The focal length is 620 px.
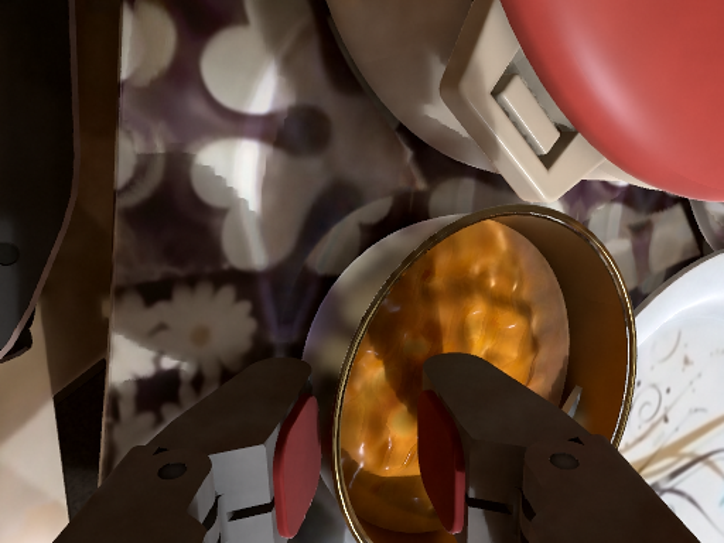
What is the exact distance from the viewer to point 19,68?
1.022 feet

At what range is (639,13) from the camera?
12.7 cm

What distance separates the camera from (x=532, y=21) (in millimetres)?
128

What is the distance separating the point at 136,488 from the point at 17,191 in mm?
250

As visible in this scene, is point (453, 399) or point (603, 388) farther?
point (603, 388)

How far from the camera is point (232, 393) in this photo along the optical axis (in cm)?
16.2

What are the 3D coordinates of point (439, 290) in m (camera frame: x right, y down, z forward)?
(0.025, 0.006, 0.202)

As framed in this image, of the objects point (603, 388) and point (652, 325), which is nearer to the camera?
point (603, 388)

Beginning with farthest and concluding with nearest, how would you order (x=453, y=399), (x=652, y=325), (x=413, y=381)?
1. (x=652, y=325)
2. (x=413, y=381)
3. (x=453, y=399)

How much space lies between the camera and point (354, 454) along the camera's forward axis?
19.4 centimetres

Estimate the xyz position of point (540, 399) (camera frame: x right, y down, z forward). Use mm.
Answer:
(45, 32, 155)

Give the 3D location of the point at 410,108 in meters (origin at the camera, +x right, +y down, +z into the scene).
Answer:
(0.015, -0.052, 0.197)

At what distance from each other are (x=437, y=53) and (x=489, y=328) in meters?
0.095

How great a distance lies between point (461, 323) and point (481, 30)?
0.103m

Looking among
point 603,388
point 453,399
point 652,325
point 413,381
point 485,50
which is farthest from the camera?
point 652,325

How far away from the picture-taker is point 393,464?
20.1cm

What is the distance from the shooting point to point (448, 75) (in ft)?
0.443

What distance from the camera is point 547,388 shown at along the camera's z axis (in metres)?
0.240

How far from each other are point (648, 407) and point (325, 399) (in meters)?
0.210

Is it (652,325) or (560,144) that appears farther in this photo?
(652,325)

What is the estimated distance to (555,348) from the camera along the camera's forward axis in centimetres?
23.7

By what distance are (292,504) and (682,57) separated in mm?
136

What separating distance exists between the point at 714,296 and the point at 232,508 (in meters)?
0.254
